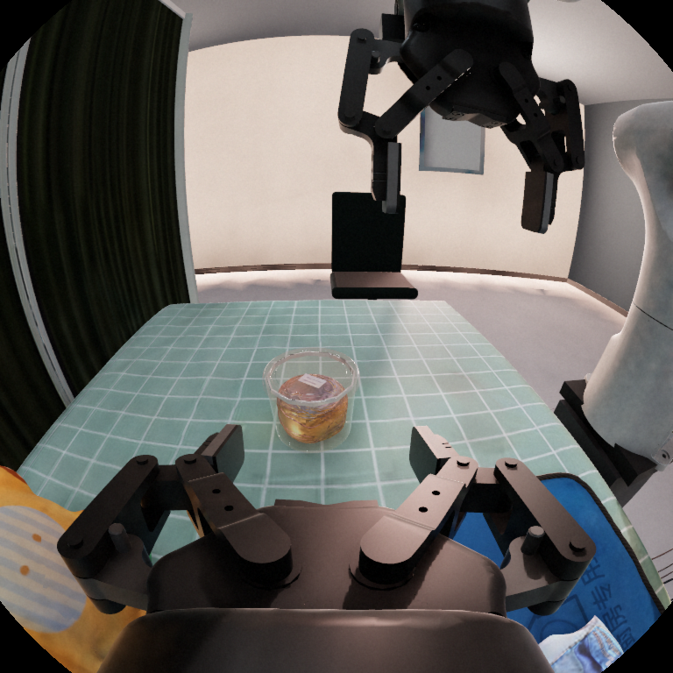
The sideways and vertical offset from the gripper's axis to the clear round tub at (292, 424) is 1.2 inches to the left and 1.1 inches down.
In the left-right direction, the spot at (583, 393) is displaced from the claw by 12.9 inches to the right.
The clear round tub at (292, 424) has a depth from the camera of 9.3 inches.
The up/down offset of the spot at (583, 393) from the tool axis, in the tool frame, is 1.3 inches down.
